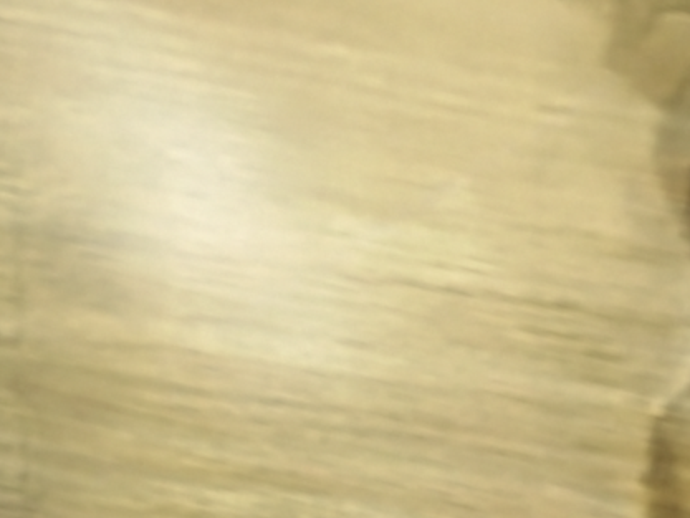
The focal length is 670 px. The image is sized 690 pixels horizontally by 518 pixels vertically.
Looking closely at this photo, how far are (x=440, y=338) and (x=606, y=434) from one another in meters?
0.042

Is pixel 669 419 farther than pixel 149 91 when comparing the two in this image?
No

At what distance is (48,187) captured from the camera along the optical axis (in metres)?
0.166

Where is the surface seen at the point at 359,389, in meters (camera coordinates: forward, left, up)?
(0.149, -0.004, -0.029)

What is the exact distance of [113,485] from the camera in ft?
0.530

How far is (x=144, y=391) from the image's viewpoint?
6.32 inches

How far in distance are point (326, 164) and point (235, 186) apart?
20 millimetres

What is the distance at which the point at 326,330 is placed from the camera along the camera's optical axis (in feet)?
0.496

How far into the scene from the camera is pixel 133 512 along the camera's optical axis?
160 mm

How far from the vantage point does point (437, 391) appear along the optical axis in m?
0.145

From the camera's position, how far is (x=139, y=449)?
16.0cm

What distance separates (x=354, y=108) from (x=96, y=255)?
2.56 inches

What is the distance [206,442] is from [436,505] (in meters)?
0.053

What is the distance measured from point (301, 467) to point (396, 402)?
0.025 metres

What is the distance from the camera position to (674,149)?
134 millimetres

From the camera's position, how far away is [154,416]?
160 mm

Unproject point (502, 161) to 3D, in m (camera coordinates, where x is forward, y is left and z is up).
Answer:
(0.143, -0.035, 0.021)

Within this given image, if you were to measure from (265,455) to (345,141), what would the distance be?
71mm

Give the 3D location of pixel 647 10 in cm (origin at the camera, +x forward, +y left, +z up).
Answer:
(13.6, -6.6, 5.4)
